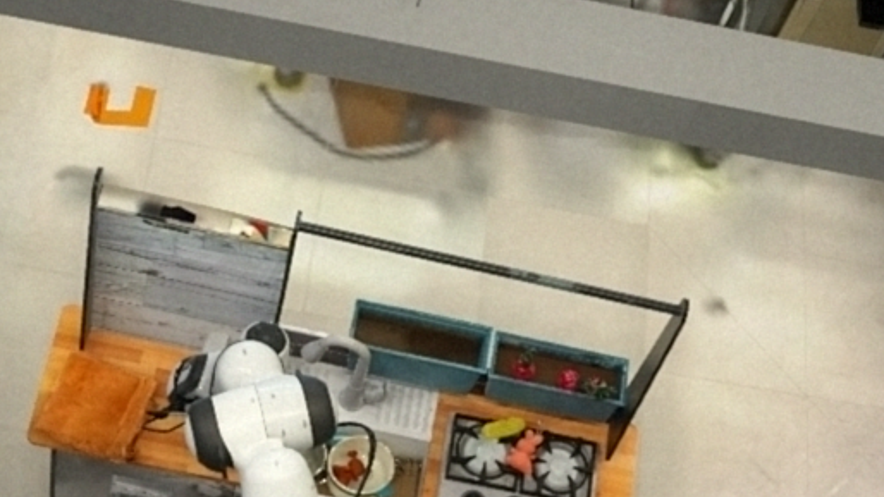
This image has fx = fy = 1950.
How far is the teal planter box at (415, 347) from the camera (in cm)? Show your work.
Actual span ≈ 26.2 cm
Edges: (349, 333), (488, 363)
Apparent span = sqrt((488 - 349)^2 + (363 - 333)^2) = 142 px
Depth = focal length * actual span / apparent span = 1950 * 26.2 / 142 = 359.8 cm
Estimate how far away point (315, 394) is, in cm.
279.4
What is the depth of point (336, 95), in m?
4.74
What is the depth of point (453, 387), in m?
3.67
